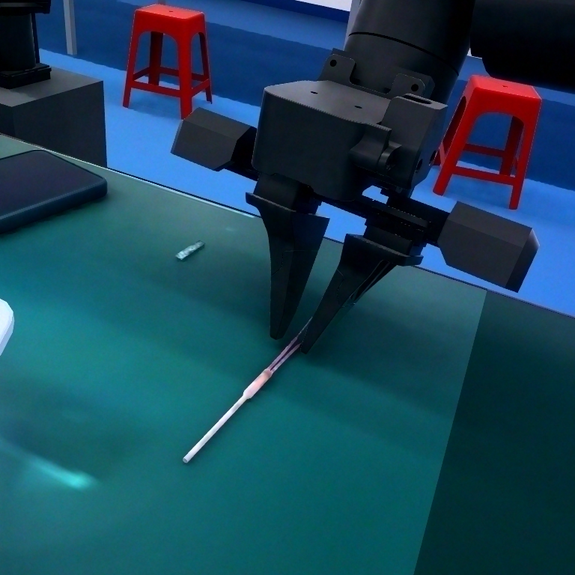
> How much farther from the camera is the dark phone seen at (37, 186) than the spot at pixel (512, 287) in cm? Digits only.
16.7
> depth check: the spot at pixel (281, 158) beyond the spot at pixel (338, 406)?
No.
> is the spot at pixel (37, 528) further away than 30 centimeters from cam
No.
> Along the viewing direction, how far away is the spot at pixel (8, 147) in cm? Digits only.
48.6
